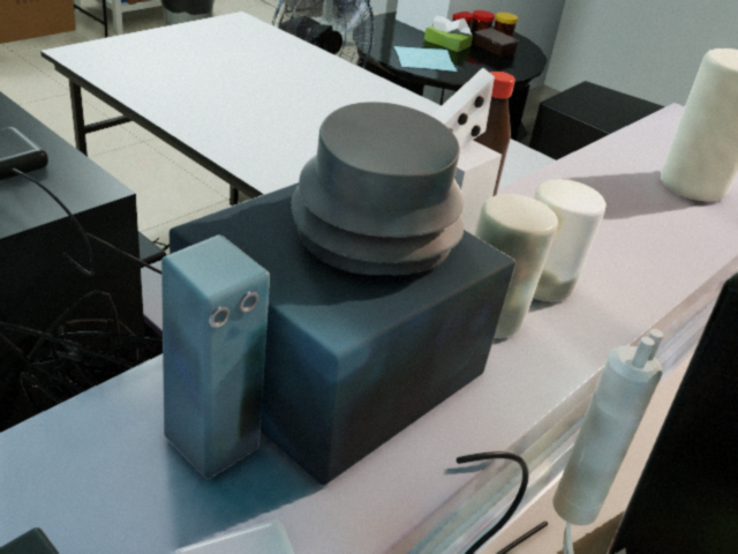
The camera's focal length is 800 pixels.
What's the camera depth reading for the spot at (9, 253)?
(A) 215.5 inches
(B) 117.6 inches
(C) 64.2 inches
(D) 35.0 inches

(D)

For the spot at (450, 398) and the blue upright block at (217, 376), how much farther from the camera is the first?
(A) 16.5 inches
(B) 7.8 inches

(B)

quick q: the dark grey stacked cylinders at (366, 167) under 10 inches from the cam?
(A) Yes
(B) No

(B)

Is it the case that the spot at (498, 135) is closer to the camera than the spot at (708, 296)?
(A) Yes
(B) No

(A)

Calculate the distance from the spot at (301, 311) to the blue upright block at (217, 376).
(A) 7.5 inches
(B) 3.7 inches
(C) 15.2 inches

(B)

how far apart the spot at (498, 135) and the dark grey stacked cylinders at (366, 167)
(A) 8.3 inches
(B) 15.7 inches
(C) 4.4 inches

(B)

Of the two, the spot at (301, 311) and the spot at (76, 294), which one is farther back?
(A) the spot at (76, 294)
(B) the spot at (301, 311)

(A)

If I'm looking through this camera, how far away is the spot at (529, 166)?
(A) 244.6 inches
(B) 48.3 inches
(C) 142.4 inches
(D) 82.9 inches

(D)

